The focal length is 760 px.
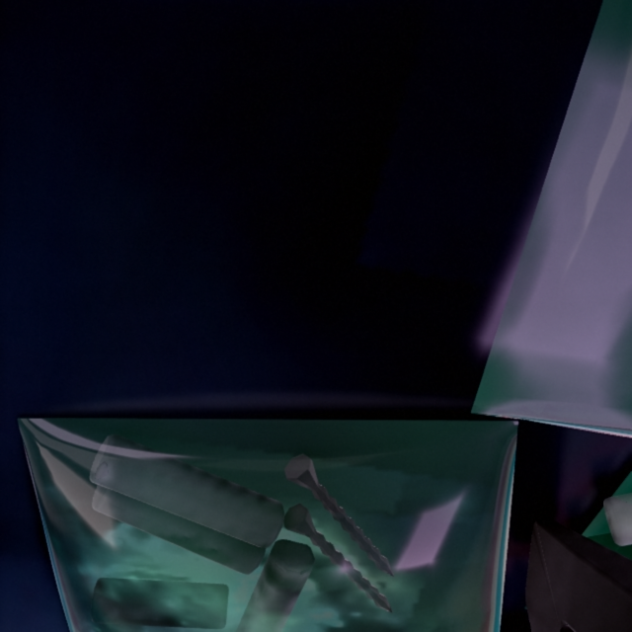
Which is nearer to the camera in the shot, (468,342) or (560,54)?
(560,54)

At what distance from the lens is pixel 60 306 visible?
0.274 feet

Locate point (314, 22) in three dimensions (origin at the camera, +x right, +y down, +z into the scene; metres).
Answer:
(0.000, -0.025, 0.064)

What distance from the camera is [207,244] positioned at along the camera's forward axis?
78 mm

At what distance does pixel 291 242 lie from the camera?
78 millimetres

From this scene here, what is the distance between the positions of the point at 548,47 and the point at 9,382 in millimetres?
69

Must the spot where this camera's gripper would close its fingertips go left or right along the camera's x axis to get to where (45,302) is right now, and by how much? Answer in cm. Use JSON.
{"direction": "left", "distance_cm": 2.1}

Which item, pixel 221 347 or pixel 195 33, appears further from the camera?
pixel 221 347

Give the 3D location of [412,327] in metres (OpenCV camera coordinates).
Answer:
(0.011, 0.001, 0.085)

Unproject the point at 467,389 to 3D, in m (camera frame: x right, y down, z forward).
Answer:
(0.018, 0.009, 0.091)

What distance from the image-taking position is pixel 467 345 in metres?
0.087

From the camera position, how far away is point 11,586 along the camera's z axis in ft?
0.390

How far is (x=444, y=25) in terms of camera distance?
6.4cm

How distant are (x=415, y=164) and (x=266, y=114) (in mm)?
15

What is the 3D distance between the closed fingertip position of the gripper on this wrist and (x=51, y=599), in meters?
0.037

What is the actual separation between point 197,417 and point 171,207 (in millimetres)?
30

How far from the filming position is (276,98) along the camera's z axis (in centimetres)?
6.8

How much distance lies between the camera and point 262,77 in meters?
0.067

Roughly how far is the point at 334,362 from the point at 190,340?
0.017m

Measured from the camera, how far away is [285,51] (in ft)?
0.215

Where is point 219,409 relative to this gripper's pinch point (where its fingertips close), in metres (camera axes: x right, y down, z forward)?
(-0.003, -0.024, -0.016)
